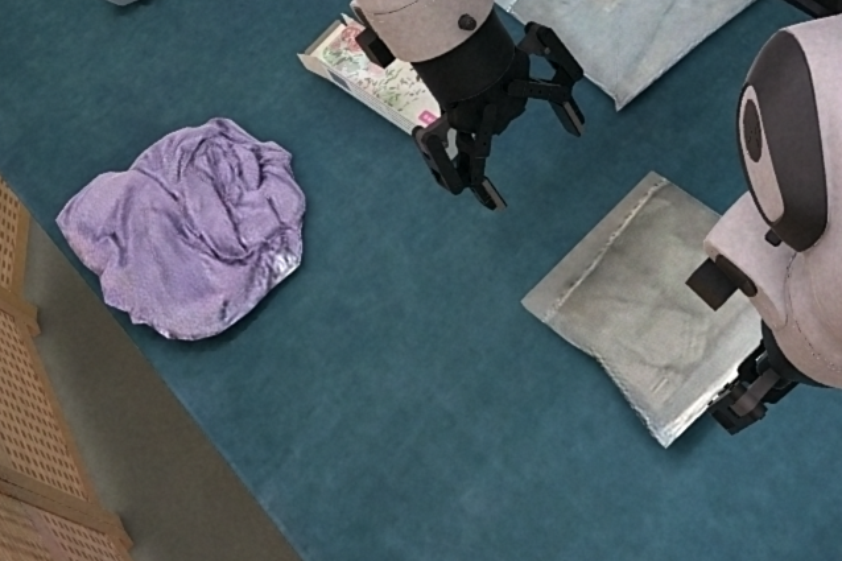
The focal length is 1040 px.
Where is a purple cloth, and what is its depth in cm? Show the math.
Pixel: (189, 229)
Edge pixels: (102, 290), (291, 171)
Size in pixels = √((291 − 102)² + (290 − 171)²) = 223 px
Real size ≈ 22.1 cm
Distance from the camera = focal length × real size ÷ size in pixels = 1040 × 22.1 ÷ 223 = 103.1 cm
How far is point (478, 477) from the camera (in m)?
0.886
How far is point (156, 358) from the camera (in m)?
1.023
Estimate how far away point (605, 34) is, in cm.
105.6
